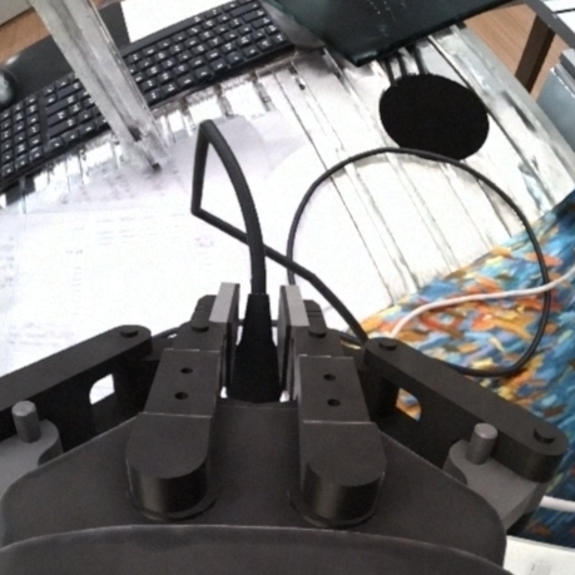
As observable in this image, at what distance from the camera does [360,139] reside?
387mm

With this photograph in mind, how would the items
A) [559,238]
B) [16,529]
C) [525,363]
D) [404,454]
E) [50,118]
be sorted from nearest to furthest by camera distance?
[16,529]
[404,454]
[525,363]
[559,238]
[50,118]

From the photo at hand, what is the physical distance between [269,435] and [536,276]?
32.7cm

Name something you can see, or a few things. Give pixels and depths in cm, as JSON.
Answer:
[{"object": "black power cable", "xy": [251, 222], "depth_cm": 15.8}, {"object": "keyboard", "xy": [196, 48], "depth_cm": 44.1}]

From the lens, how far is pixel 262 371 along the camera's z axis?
155mm

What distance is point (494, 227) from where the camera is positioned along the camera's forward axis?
347 mm

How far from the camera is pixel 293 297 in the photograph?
146 mm

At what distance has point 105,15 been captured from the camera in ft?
1.702

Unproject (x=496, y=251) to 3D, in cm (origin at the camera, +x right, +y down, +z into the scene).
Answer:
(17.3, -2.8, 33.9)

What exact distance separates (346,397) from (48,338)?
0.346m

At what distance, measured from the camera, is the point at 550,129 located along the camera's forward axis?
37.2cm

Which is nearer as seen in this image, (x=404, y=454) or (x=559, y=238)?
(x=404, y=454)

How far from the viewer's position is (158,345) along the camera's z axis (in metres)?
0.116

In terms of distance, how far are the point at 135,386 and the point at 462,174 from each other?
0.345m

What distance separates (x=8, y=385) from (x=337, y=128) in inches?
14.63

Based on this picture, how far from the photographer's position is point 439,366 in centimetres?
10.5

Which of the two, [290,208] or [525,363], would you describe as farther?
[290,208]

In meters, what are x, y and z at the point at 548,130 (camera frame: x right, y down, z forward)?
(0.261, -0.150, 0.372)
